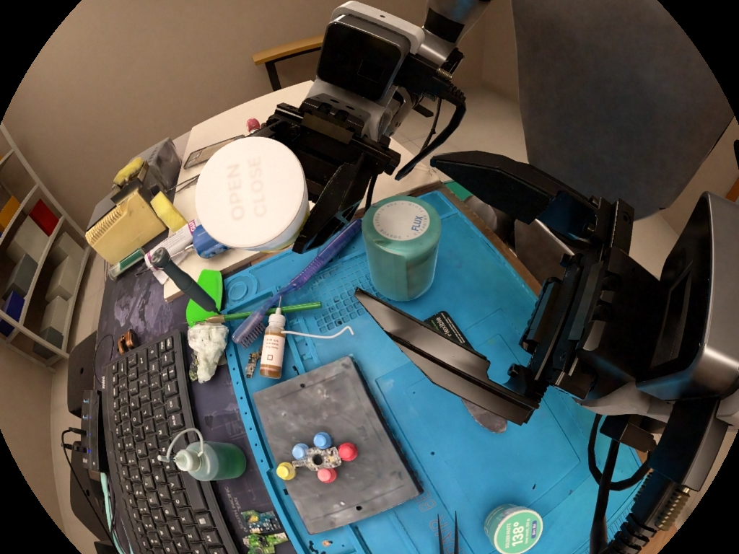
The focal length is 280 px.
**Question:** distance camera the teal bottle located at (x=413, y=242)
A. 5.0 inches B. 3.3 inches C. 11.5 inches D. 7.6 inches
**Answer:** D

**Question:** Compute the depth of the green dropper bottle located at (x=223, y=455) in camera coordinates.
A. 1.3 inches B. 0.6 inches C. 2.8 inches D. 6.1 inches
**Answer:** D

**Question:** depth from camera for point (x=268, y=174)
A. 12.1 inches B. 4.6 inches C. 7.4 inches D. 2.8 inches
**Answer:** D

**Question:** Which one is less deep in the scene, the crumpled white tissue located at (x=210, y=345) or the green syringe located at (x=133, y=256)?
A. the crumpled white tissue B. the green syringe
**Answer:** A

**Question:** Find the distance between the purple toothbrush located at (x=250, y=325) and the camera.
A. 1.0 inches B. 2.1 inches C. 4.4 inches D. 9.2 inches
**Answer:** D

